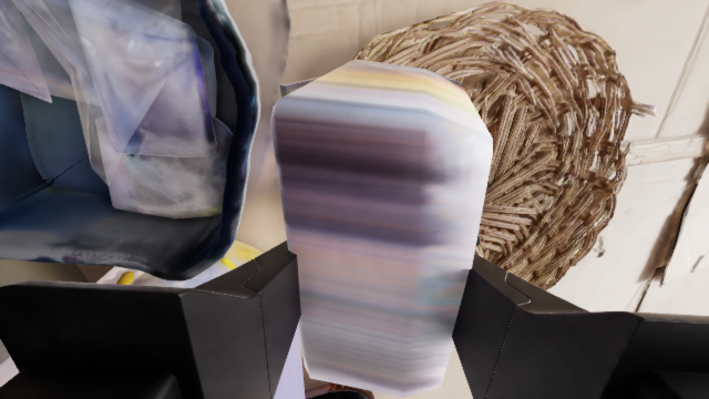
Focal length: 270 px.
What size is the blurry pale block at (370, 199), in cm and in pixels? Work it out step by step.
True size ≈ 12.3 cm
Edge pixels: (336, 383), (395, 64)
Apparent size = √((395 − 336)² + (383 − 64)²) = 324 px
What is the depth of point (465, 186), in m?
0.066
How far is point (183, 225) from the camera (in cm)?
28.5
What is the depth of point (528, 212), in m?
0.381
